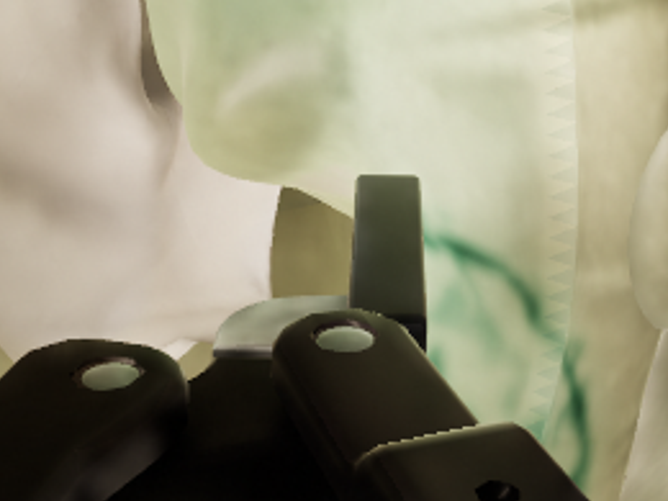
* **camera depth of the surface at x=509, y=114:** 7 in.
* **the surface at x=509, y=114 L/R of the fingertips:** Left.
